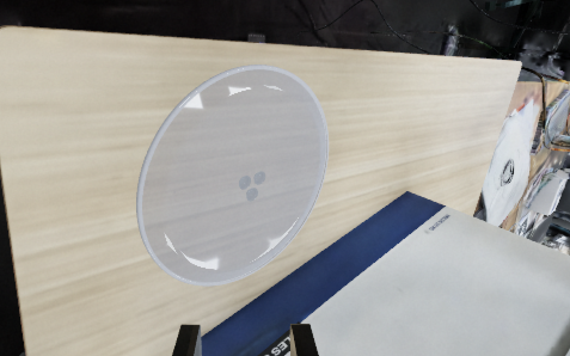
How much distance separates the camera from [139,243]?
1.105 ft

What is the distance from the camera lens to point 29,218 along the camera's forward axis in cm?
26.3

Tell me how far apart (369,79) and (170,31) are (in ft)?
2.64

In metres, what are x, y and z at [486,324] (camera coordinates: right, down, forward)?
(0.217, 0.158, 0.438)

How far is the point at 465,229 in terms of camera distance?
0.57 metres

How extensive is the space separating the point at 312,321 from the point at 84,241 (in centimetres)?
27.3

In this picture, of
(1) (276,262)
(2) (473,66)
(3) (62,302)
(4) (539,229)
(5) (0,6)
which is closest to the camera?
(3) (62,302)

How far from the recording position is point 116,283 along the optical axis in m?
0.34

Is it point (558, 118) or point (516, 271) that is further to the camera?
point (558, 118)

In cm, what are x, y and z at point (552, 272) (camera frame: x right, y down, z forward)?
(32.5, 11.5, 49.8)

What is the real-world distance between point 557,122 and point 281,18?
985 mm

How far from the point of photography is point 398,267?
0.51 meters

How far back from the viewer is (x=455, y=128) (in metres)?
0.71

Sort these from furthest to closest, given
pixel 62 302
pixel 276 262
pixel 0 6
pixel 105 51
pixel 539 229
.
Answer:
pixel 539 229
pixel 0 6
pixel 276 262
pixel 62 302
pixel 105 51

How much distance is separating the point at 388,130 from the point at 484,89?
0.978ft

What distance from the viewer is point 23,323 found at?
0.29m

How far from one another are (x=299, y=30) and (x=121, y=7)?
68.3 cm

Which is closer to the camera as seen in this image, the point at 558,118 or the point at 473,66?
the point at 473,66

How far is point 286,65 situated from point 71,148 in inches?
8.66

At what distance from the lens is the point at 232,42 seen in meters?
0.33

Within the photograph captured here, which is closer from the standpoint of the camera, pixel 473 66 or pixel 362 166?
pixel 362 166

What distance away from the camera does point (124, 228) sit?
32.1 cm

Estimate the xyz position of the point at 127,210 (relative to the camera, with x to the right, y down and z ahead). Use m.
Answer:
(-0.139, 0.029, 0.317)
